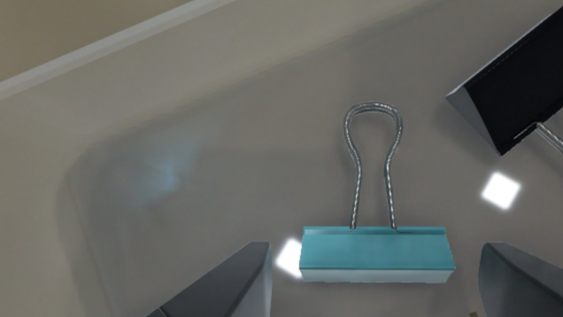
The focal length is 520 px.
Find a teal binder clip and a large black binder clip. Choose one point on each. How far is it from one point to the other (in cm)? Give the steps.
Teal binder clip: at (349, 256), depth ~ 10.9 cm
Large black binder clip: at (545, 61), depth ~ 11.4 cm
Difference in the image plane ~ 6.1 cm
Depth difference = 11.4 - 10.9 = 0.5 cm
Straight-line distance = sqrt(difference in the image plane**2 + depth difference**2) = sqrt(6.1**2 + 0.5**2) = 6.1 cm
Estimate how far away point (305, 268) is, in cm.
10.7
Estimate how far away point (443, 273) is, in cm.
10.8
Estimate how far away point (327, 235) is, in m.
0.12
